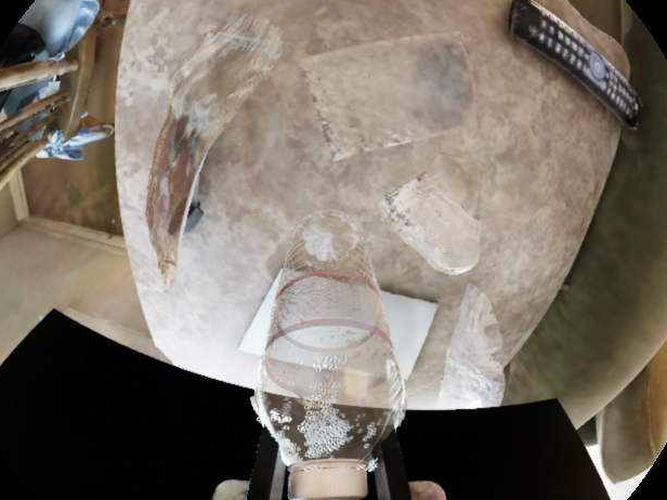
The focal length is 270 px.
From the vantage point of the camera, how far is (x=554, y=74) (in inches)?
5.91

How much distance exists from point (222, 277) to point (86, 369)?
16.4 centimetres

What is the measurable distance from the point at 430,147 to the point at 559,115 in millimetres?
151

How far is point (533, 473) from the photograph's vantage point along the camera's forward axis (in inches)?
5.48

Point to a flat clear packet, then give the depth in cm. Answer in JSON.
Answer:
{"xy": [407, 106], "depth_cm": 17.0}

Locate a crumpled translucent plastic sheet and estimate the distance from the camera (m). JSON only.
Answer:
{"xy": [476, 364], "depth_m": 0.275}

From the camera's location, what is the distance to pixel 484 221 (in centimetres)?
22.7

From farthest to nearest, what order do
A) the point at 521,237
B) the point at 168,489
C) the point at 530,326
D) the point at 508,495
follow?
the point at 530,326
the point at 521,237
the point at 508,495
the point at 168,489

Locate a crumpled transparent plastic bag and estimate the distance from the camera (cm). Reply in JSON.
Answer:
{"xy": [185, 130], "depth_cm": 15.2}

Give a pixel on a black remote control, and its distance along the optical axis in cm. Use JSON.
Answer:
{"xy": [528, 29], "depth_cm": 12.1}

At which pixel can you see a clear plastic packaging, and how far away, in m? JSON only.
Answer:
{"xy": [450, 193], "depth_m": 0.189}

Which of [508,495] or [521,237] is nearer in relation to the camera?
[508,495]

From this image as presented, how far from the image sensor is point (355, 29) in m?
0.150

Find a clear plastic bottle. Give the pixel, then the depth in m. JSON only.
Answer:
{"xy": [324, 398], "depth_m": 0.078}

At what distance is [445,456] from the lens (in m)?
0.162

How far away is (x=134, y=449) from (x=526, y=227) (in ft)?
1.267

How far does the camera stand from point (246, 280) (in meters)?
0.258

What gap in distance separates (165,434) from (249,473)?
0.205 ft

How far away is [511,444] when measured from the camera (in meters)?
0.175

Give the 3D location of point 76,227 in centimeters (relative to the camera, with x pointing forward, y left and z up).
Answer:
(79.8, 115.1, 10.1)

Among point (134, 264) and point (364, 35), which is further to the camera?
point (134, 264)

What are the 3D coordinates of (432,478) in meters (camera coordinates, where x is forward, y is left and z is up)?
(0.142, -0.077, -0.176)

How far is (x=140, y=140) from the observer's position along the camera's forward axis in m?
0.184
